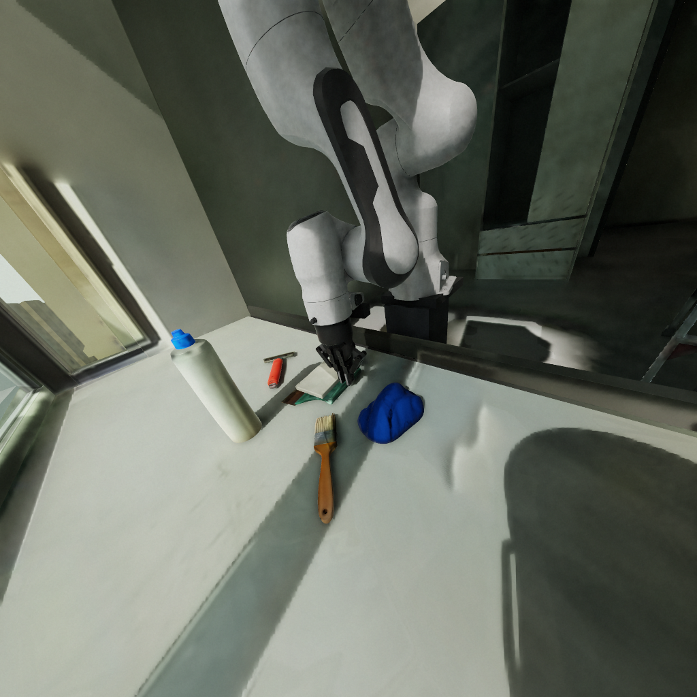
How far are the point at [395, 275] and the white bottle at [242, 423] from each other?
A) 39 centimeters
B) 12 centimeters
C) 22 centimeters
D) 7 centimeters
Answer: A
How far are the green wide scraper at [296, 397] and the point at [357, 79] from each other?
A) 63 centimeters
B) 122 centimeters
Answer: A
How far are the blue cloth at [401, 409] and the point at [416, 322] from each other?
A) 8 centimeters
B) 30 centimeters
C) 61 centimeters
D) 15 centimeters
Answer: B
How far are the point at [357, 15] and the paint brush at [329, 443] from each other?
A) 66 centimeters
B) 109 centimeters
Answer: A
